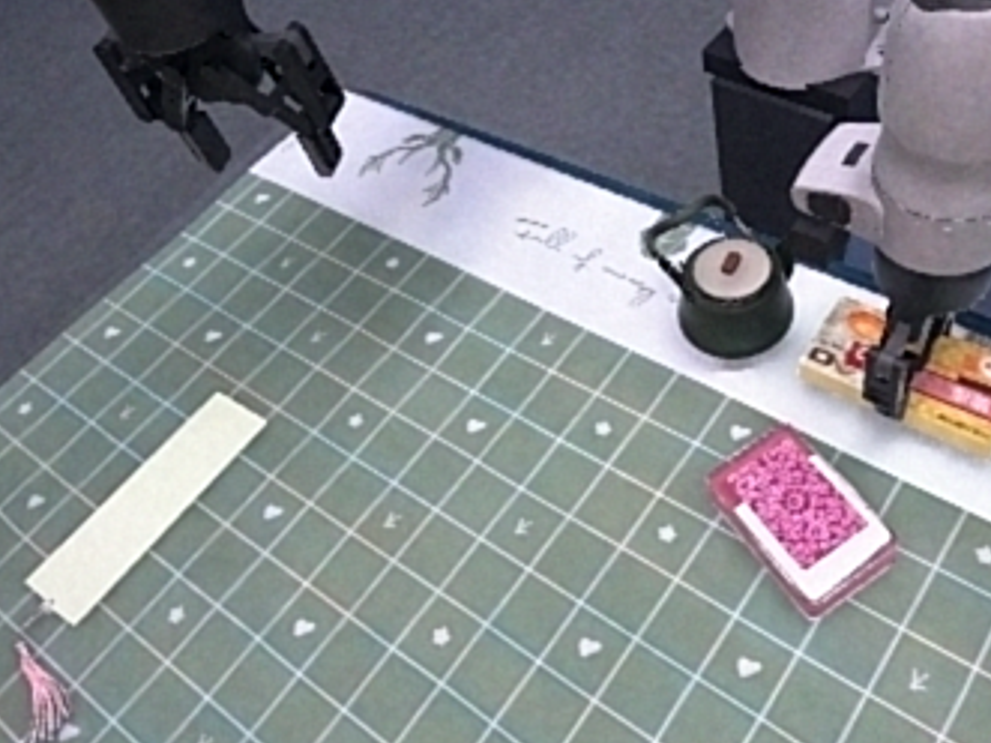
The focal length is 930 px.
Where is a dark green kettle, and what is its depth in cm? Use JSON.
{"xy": [714, 331], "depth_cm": 72.4}
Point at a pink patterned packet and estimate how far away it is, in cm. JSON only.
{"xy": [800, 501], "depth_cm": 64.5}
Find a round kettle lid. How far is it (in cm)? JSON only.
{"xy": [717, 268], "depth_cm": 72.1}
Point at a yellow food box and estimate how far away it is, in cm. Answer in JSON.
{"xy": [956, 396], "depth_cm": 66.6}
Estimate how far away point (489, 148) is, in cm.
95.6
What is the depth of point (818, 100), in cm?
90.3
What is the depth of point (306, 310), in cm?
86.6
